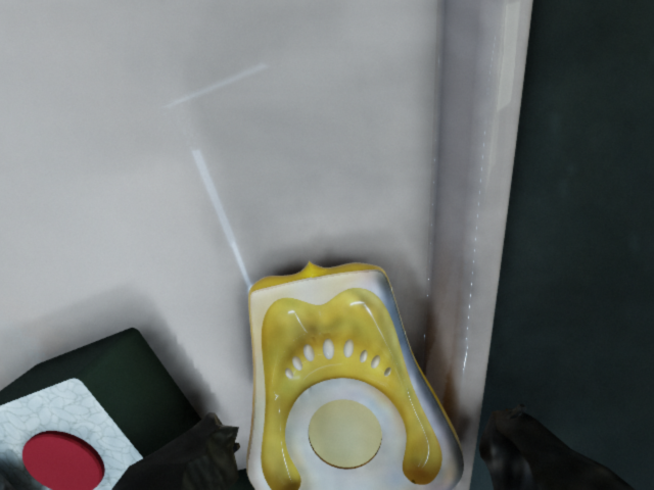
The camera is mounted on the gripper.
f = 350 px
Q1. How far into the scene is the surface at (207, 343), counting from the camera?
A. 0.09 m
B. 0.22 m
C. 0.35 m
D. 0.14 m
A1. A

Q2. How far is the surface at (562, 55) from where the picture was taken?
A. 0.03 m
B. 0.07 m
C. 0.30 m
D. 0.14 m
A2. B

Q3. Depth estimate for the surface at (614, 248), please.
A. 0.08 m
B. 0.16 m
A3. A

Q4. Looking at this photo, what's the depth of the surface at (308, 476)?
A. 0.16 m
B. 0.08 m
C. 0.04 m
A4. B

